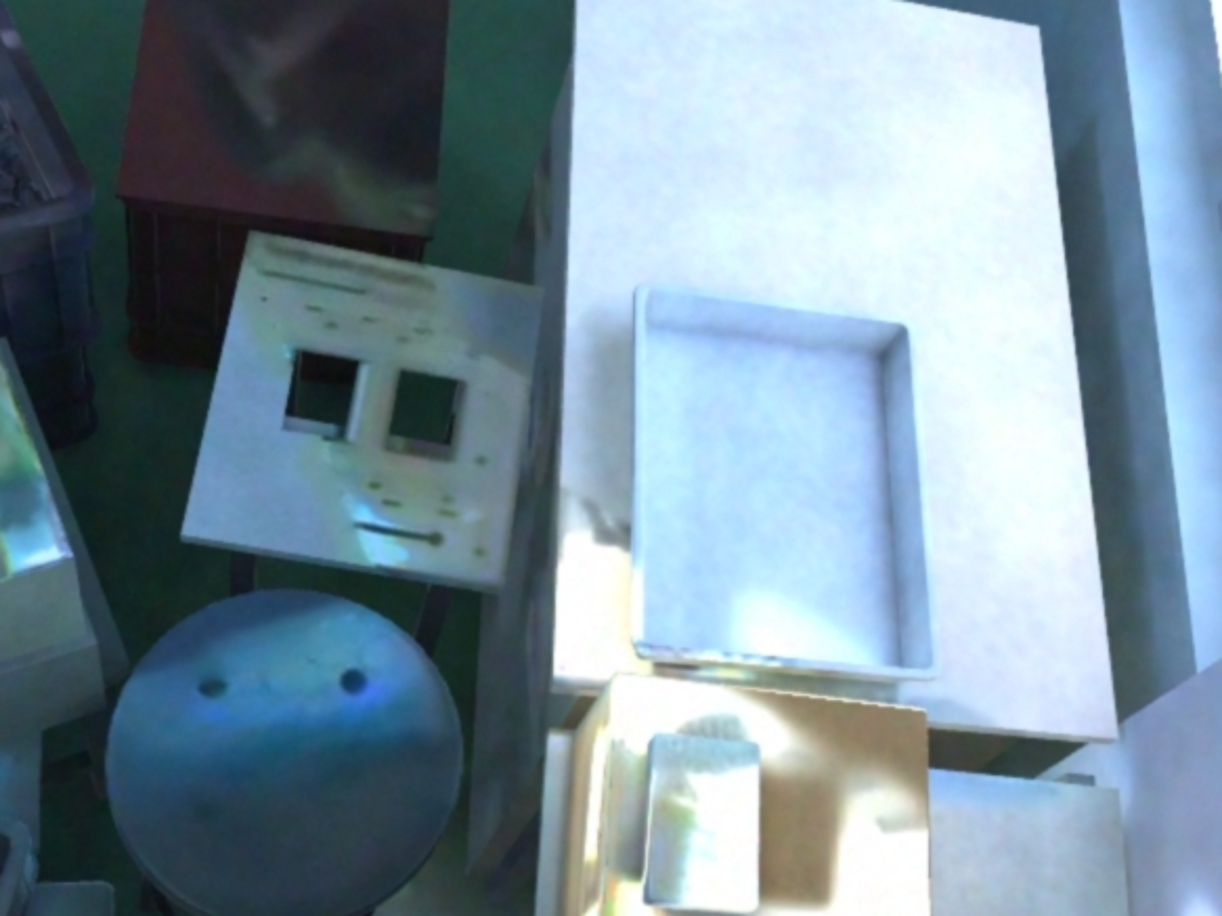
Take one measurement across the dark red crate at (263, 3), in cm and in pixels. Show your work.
True size ≈ 37.7 cm
Edge pixels: (127, 108), (439, 156)
Size in pixels = √((439 - 127)² + (156 - 108)²) = 316 px
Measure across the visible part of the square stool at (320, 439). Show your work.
True size ≈ 32.4 cm
Edge pixels: (207, 417), (517, 479)
Size in pixels = √((517 - 207)² + (479 - 417)²) = 316 px
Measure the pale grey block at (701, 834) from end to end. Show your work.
True size ≈ 13.9 cm
Edge pixels: (699, 911), (705, 738)
Size in pixels = √((705 - 699)² + (911 - 738)²) = 173 px
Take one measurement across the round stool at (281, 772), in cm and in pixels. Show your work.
True size ≈ 33.4 cm
Edge pixels: (104, 759), (460, 786)
Size in pixels = √((460 - 104)² + (786 - 759)²) = 357 px
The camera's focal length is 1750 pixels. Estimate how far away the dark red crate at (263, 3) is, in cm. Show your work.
Distance = focal length · true size / size in pixels = 1750 · 37.7 / 316 = 208.8 cm
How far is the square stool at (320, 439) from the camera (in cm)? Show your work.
Distance = focal length · true size / size in pixels = 1750 · 32.4 / 316 = 179.4 cm
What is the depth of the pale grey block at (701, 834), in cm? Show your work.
Distance = focal length · true size / size in pixels = 1750 · 13.9 / 173 = 140.6 cm
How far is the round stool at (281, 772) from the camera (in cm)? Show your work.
Distance = focal length · true size / size in pixels = 1750 · 33.4 / 357 = 163.7 cm
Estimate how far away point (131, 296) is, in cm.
234.9
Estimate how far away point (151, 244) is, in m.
2.18
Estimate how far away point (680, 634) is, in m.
1.66
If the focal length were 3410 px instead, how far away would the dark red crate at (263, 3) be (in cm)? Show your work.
Distance = focal length · true size / size in pixels = 3410 · 37.7 / 316 = 406.8 cm
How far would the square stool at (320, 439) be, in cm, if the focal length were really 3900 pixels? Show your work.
Distance = focal length · true size / size in pixels = 3900 · 32.4 / 316 = 399.9 cm
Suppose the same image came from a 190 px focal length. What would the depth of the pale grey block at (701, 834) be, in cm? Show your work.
Distance = focal length · true size / size in pixels = 190 · 13.9 / 173 = 15.3 cm
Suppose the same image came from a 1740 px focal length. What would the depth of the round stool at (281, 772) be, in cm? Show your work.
Distance = focal length · true size / size in pixels = 1740 · 33.4 / 357 = 162.8 cm
